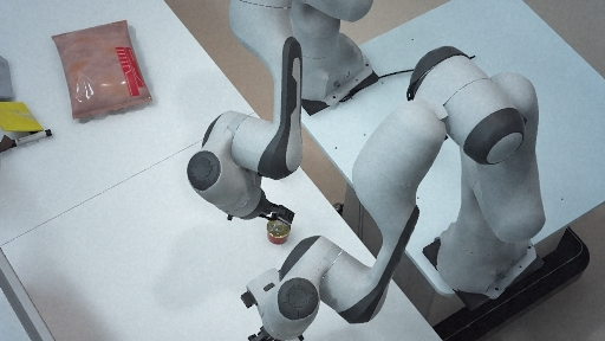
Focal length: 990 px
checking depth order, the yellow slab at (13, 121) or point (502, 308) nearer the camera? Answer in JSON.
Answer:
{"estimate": "yellow slab at (13, 121)"}
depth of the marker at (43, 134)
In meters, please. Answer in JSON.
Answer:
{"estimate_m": 2.29}
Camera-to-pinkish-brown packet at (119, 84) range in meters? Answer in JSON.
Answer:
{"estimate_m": 2.33}
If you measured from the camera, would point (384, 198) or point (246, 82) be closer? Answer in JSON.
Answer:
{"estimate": "point (384, 198)"}
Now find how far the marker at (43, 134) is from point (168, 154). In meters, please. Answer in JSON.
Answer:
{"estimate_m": 0.29}
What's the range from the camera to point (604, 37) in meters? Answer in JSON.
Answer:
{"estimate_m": 3.58}
